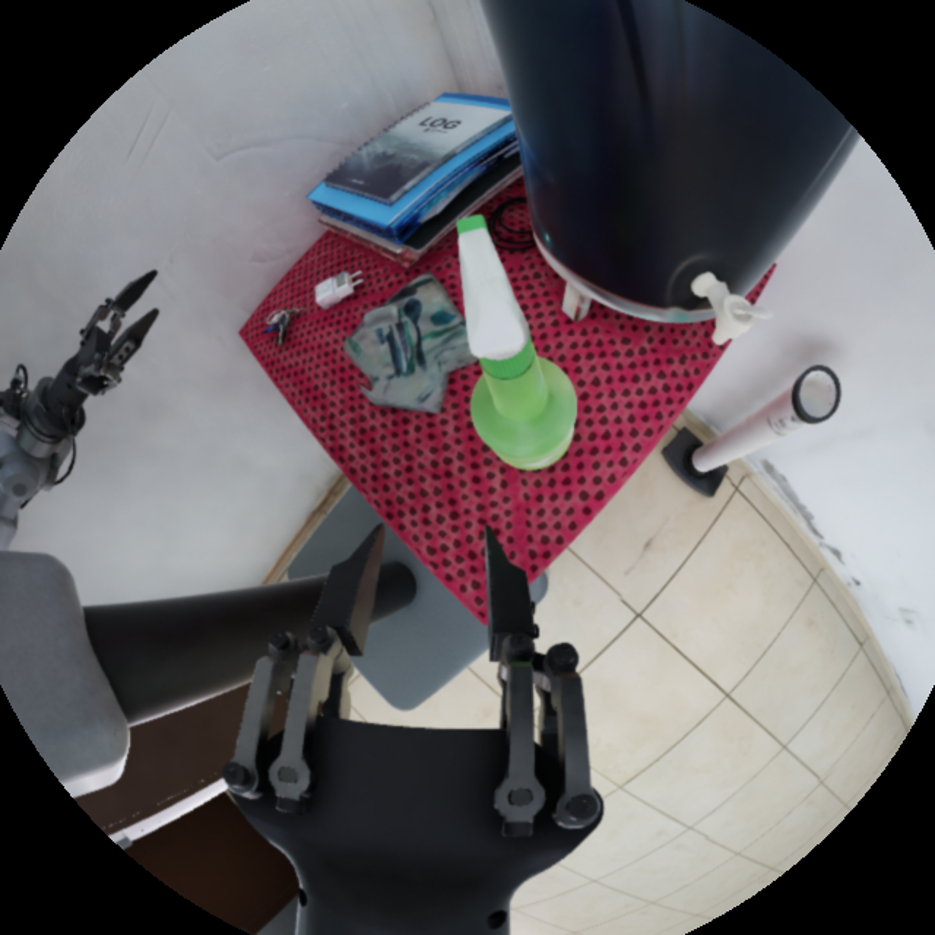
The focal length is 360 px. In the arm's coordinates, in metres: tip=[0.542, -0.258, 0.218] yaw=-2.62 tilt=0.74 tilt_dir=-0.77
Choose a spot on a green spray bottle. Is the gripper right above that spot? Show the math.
Green spray bottle: at (526, 436)
Going straight down, the gripper lands at: (500, 523)
Gap right in the image ≈ 0.035 m
Gap up in the image ≈ 0.062 m
Image right, in the arm's axes = (cos(yaw), sin(yaw)) = (cos(-2.62), sin(-2.62)) = (-0.867, -0.498)
Image up, in the arm's axes = (-sin(yaw), cos(yaw)) = (0.498, -0.867)
Move = gap right · image right + gap up · image up = 0.035 · (-0.867, -0.498) + 0.062 · (0.498, -0.867) = (0.001, -0.071) m
Target = tip + move = (0.542, -0.258) + (0.001, -0.071) = (0.543, -0.329) m
Distance to move = √(0.001² + (-0.071)²) = 0.071 m
Lined up (within 0.02 m)? 0.071 ≥ 0.02, so no
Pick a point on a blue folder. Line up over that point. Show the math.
Blue folder: at (387, 218)
Going straight down, the gripper lands at: (500, 523)
Gap right in the image ≈ -0.105 m
Gap up in the image ≈ 0.336 m
Image right, in the arm's axes = (cos(yaw), sin(yaw)) = (cos(-2.62), sin(-2.62)) = (-0.867, -0.498)
Image up, in the arm's axes = (-sin(yaw), cos(yaw)) = (0.498, -0.867)
Move = gap right · image right + gap up · image up = -0.105 · (-0.867, -0.498) + 0.336 · (0.498, -0.867) = (0.258, -0.239) m
Target = tip + move = (0.542, -0.258) + (0.258, -0.239) = (0.800, -0.497) m
Distance to move = √(0.258² + (-0.239)²) = 0.352 m
Lined up already (within 0.02 m)? 0.352 ≥ 0.02, so no
